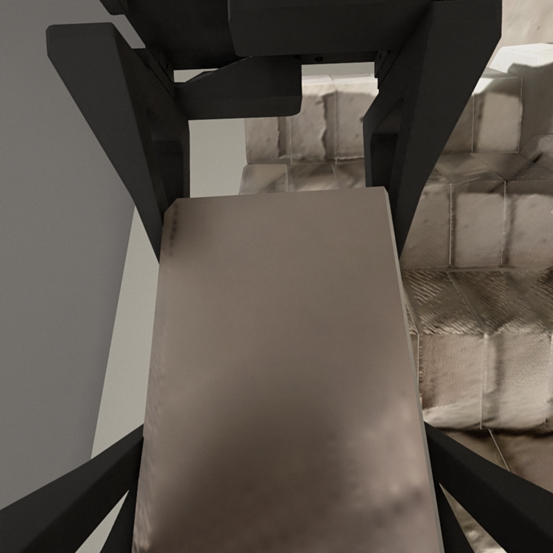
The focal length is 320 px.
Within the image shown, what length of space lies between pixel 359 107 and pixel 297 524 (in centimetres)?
57.8

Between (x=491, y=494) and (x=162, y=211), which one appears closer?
(x=491, y=494)

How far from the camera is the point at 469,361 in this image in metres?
0.37

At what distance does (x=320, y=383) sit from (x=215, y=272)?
0.04 meters

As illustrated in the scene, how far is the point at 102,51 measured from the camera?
0.08 meters

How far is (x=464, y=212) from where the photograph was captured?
446 millimetres

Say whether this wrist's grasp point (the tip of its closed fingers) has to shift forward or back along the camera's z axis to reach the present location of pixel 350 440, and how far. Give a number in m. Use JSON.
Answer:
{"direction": "back", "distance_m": 0.029}

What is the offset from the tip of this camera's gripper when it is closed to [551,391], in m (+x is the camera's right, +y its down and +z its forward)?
(0.320, 0.085, 0.267)

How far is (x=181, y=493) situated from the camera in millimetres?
76

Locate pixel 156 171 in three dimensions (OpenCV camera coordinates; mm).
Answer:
(-39, -34, 103)

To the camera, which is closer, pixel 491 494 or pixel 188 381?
pixel 491 494

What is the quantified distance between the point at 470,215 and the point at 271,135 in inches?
12.96

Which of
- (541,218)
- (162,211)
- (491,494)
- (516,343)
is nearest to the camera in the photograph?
(491,494)

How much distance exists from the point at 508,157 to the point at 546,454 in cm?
41.8

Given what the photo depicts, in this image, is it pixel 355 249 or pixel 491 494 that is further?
pixel 355 249

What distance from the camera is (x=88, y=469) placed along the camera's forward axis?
0.07m

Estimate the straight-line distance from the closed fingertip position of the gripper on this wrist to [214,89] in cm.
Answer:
13.0

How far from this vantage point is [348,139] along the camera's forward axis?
1.748ft

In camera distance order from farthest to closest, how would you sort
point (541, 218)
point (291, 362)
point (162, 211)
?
point (541, 218) → point (162, 211) → point (291, 362)

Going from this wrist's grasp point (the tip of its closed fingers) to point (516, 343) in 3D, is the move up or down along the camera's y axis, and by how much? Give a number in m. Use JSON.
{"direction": "down", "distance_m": 0.026}

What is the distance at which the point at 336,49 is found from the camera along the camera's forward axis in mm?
98

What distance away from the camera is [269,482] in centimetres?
7.6

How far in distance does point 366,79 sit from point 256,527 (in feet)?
2.09

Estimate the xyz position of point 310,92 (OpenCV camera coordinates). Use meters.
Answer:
(0.055, -0.301, 0.521)

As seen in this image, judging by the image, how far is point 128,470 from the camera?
0.08 metres

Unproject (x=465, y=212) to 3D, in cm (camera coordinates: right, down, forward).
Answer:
(26.4, -9.0, 44.6)
